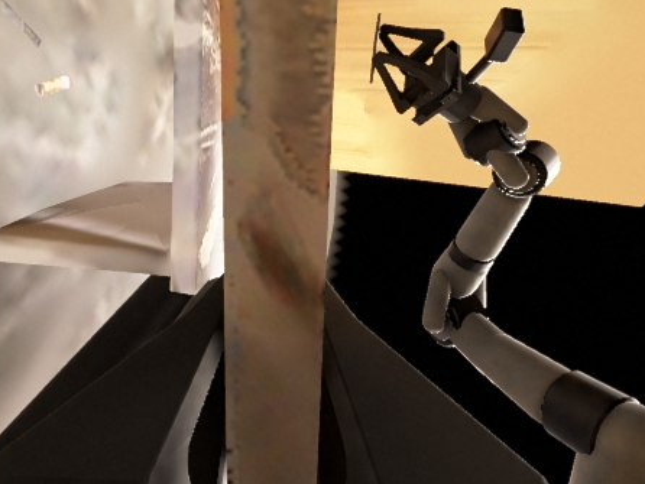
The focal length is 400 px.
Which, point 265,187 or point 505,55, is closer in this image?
point 265,187

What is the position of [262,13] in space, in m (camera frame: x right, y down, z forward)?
(-0.010, -0.036, 0.059)

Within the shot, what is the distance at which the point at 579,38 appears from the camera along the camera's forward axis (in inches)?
40.97

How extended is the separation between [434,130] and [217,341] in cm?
143.7

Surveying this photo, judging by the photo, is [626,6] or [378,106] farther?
[378,106]

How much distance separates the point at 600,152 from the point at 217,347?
1577 millimetres

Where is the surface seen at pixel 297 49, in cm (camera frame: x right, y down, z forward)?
(-0.5, -3.1, 6.1)

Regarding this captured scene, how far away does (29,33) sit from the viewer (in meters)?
0.311

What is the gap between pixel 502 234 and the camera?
1.993 feet

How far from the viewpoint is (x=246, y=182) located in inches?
2.63

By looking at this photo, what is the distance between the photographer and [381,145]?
1.521 metres

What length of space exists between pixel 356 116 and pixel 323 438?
1.407m

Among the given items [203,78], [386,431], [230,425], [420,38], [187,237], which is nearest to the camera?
[386,431]

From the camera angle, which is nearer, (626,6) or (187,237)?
(187,237)

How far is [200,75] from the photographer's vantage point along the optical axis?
251 millimetres

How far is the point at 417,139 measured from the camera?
4.773 ft

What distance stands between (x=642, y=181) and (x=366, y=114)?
90.4cm

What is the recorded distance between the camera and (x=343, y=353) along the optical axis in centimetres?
7.1

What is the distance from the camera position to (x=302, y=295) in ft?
0.244

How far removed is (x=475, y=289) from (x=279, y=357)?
0.673 meters

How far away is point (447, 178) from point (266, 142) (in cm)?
164.7

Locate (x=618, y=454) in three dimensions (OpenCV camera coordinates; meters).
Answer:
(0.300, 0.217, 0.488)

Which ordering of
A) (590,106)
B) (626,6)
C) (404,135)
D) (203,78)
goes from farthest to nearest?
(404,135) → (590,106) → (626,6) → (203,78)
